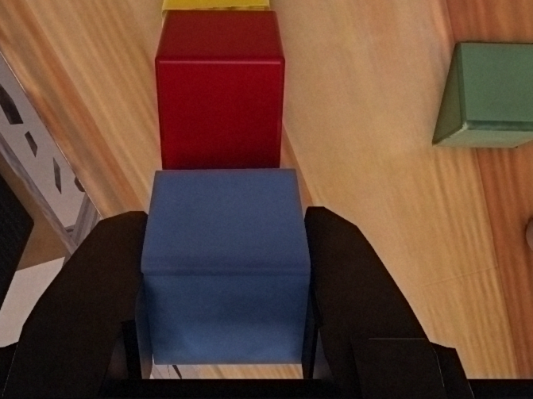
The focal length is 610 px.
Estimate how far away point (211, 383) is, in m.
0.097
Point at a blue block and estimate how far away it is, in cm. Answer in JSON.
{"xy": [242, 296], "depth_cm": 11.0}
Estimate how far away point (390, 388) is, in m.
0.088
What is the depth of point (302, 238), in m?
0.111
